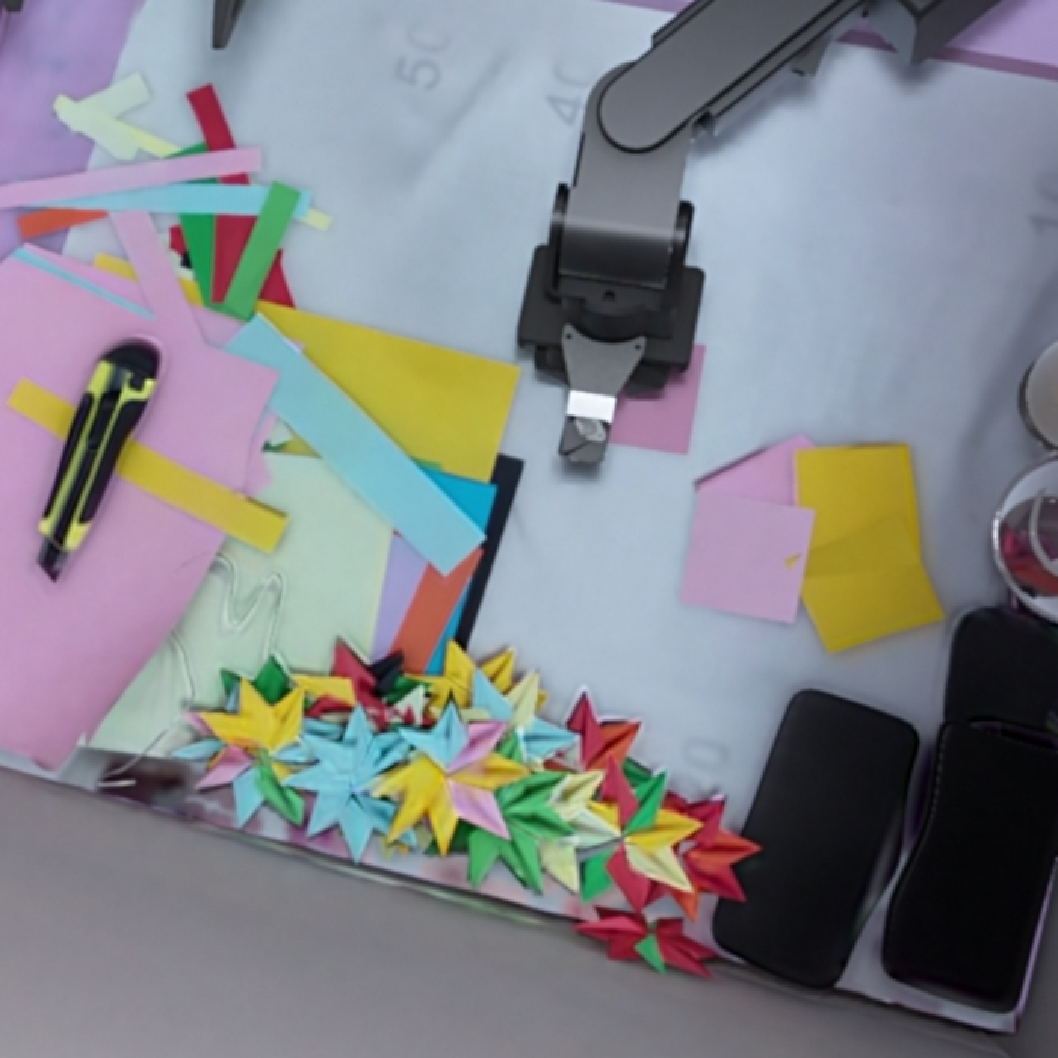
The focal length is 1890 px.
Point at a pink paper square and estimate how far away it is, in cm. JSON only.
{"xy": [723, 556], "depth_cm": 119.3}
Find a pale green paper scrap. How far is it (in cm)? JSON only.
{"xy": [97, 108], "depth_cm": 128.5}
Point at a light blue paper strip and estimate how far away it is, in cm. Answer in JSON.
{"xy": [383, 469], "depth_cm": 122.5}
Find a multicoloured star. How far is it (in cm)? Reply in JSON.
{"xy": [623, 869], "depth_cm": 116.9}
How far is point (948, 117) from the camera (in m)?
1.20
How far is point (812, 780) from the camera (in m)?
1.17
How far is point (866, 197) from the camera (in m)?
1.20
